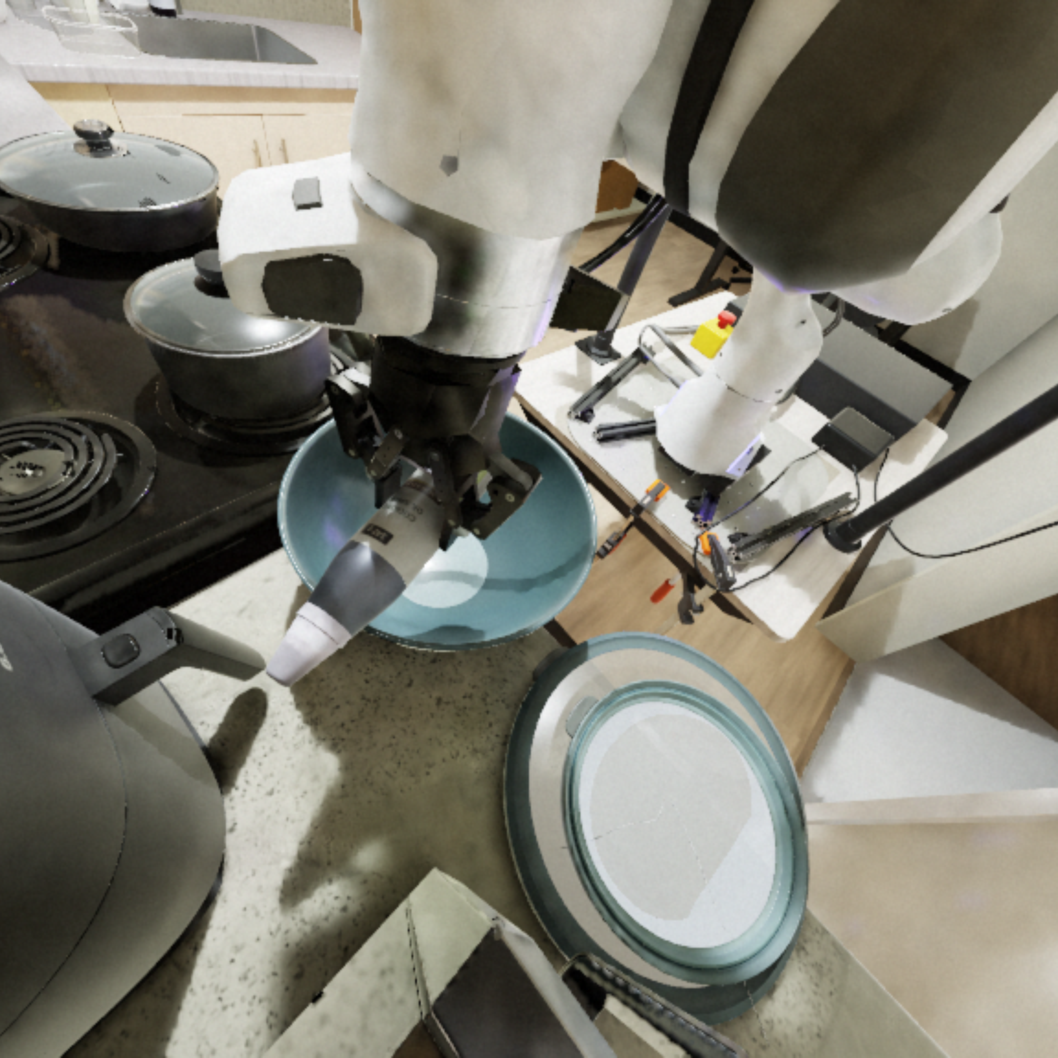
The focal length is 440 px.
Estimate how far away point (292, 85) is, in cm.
142.2
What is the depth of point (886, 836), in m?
0.72
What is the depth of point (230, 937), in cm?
31.6
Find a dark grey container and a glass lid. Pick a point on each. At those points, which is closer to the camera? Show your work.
Dark grey container: at (166, 888), depth ≈ 25.6 cm
Glass lid: at (129, 184), depth ≈ 58.5 cm
Comparison: 25.6 < 58.5
Closer: dark grey container
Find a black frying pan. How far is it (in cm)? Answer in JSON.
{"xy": [204, 219], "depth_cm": 66.0}
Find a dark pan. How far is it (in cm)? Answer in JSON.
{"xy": [258, 382], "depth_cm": 46.4}
